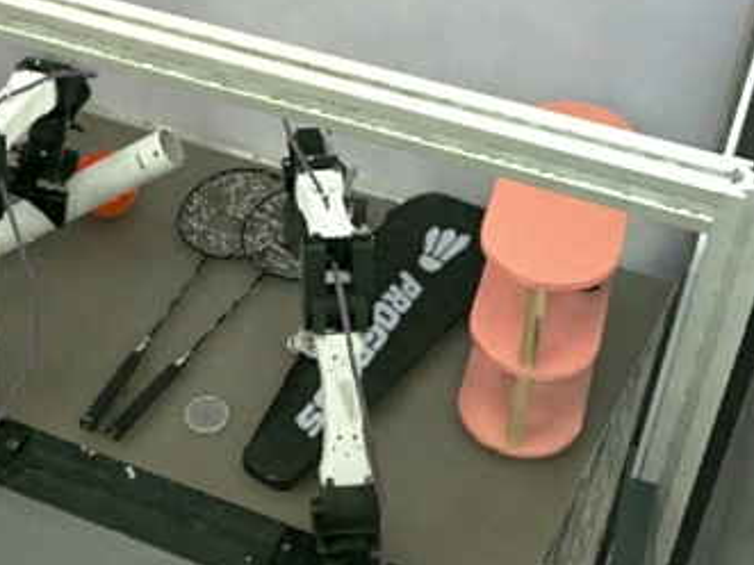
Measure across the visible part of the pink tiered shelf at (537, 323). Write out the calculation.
Real span ≈ 18.2 cm
Edges: (474, 309), (601, 338)
Apparent span = √((601 − 474)² + (338 − 309)²) = 130 px
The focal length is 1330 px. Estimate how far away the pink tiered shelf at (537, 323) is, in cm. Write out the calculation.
Distance from the camera = focal length × real span ÷ apparent span = 1330 × 18.2 ÷ 130 = 186.2 cm
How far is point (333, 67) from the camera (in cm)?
98.4
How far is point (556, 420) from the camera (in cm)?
198.0
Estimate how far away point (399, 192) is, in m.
2.42
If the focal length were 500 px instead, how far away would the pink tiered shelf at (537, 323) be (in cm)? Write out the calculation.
Distance from the camera = focal length × real span ÷ apparent span = 500 × 18.2 ÷ 130 = 70.0 cm
